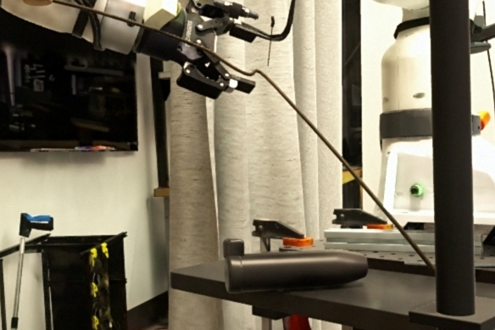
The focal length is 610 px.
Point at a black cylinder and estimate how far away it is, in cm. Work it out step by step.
Position in the image: (258, 279)
Opposite edges: (223, 265), (367, 265)
Size in pixels = 367 − 223 = 144 px
Physical size ≈ 15.3 cm
Depth = focal length × physical size ÷ size in pixels = 610 × 15.3 ÷ 144 = 64.8 cm
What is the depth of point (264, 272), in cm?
61.5
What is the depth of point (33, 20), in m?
0.74
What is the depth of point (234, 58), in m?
1.27
